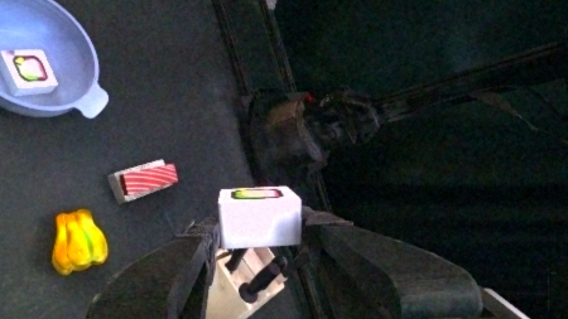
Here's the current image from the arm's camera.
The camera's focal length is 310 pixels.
Prompt: Along the approach vector, what's the offset from the TCP to the white block at [29, 63]? No need to be exact.
Response: 9 inches

Prompt: Along the approach vector, what's the offset from the TCP to the knife at [237, 256]? No need to be exact.
Response: 5 inches

Prompt: Tell me which way, left or right, the TCP should go for the white block at [29, 63].
Response: left

